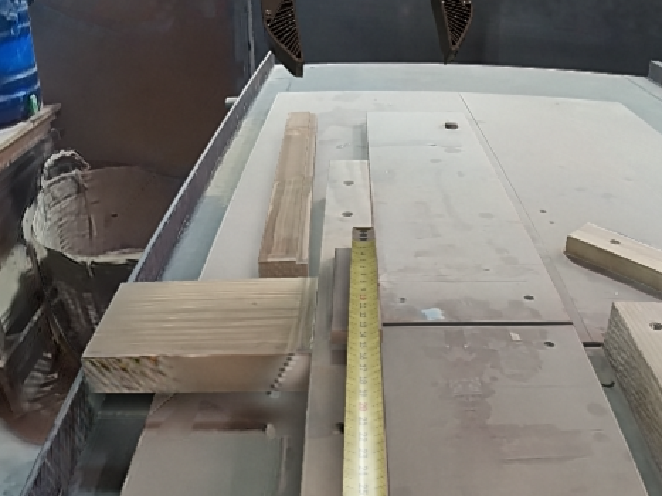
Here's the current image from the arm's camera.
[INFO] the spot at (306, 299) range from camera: 17 inches
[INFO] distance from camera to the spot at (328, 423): 12 inches
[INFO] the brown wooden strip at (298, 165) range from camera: 27 inches
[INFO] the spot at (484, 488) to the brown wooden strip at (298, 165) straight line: 18 inches
